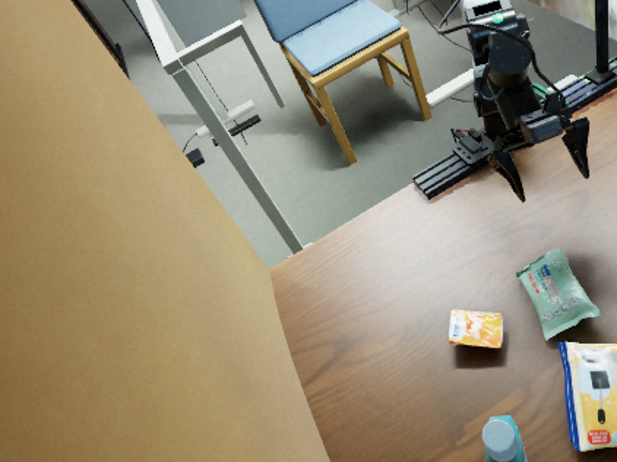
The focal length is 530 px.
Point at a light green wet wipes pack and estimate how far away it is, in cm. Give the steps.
Position in the image: (547, 279)
Edge pixels: (532, 302), (577, 281)
Size in pixels = √((577 - 532)² + (302 - 281)²) = 50 px
Real size ≈ 7.1 cm
Depth = focal length × real size / size in pixels = 530 × 7.1 / 50 = 75.3 cm
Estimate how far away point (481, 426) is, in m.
0.717
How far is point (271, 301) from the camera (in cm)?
93.5
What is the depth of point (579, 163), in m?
0.769
